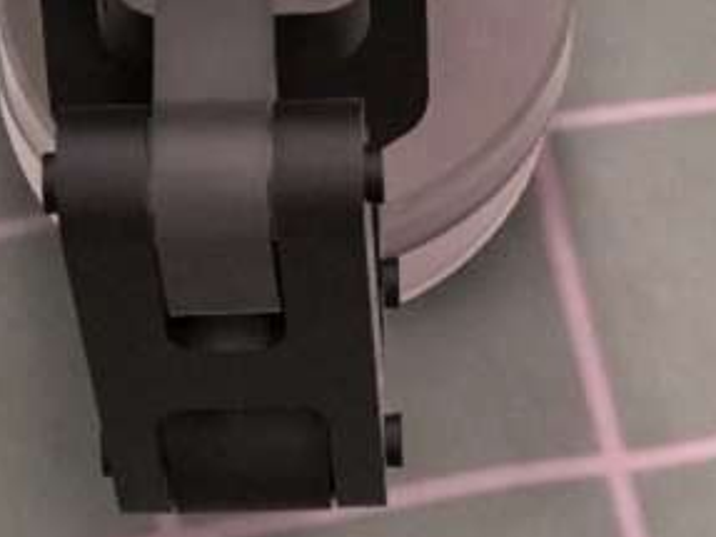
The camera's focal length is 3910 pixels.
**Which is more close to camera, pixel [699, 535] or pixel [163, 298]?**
Comparing pixel [699, 535] with pixel [163, 298], the nearer to the camera is pixel [163, 298].

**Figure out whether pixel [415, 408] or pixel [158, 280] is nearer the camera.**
Of pixel [158, 280] and pixel [415, 408], the shallower in depth is pixel [158, 280].

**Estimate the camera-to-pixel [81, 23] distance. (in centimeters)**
Measured from the camera, pixel [81, 23] is 35 cm away.

